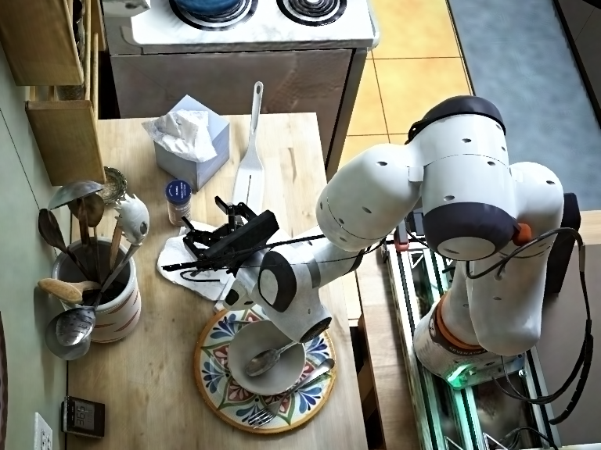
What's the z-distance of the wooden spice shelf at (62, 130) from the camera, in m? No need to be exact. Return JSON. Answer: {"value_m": 1.2}
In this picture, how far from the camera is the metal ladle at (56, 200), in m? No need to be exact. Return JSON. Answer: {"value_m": 1.2}
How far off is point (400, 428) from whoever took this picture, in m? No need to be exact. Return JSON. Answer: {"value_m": 1.5}
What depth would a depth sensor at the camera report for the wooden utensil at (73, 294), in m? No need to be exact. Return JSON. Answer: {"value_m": 1.2}
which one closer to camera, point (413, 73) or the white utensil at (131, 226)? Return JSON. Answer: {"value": "white utensil at (131, 226)"}
